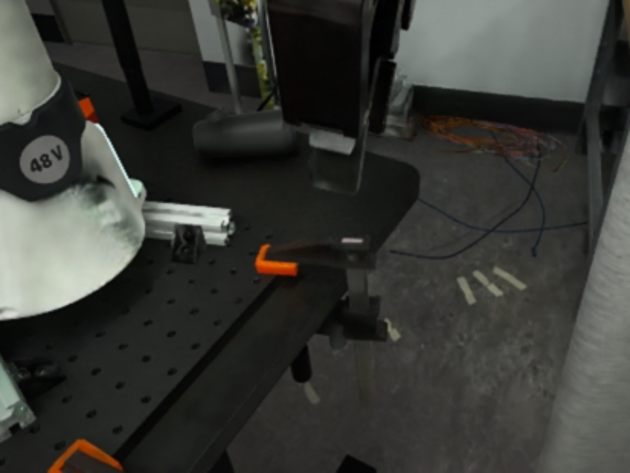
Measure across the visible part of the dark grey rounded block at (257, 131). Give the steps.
Actual span ≈ 11.4 cm
Opposite edges: (194, 131), (295, 131)
Apparent span = 295 - 194 = 101 px
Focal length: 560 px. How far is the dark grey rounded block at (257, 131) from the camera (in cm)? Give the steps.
Depth = focal length × actual span / apparent span = 560 × 11.4 / 101 = 63.2 cm
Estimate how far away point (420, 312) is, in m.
1.561
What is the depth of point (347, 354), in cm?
145.4
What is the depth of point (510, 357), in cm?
144.0
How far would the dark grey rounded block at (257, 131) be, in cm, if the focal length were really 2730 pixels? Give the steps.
Depth = focal length × actual span / apparent span = 2730 × 11.4 / 101 = 308.1 cm
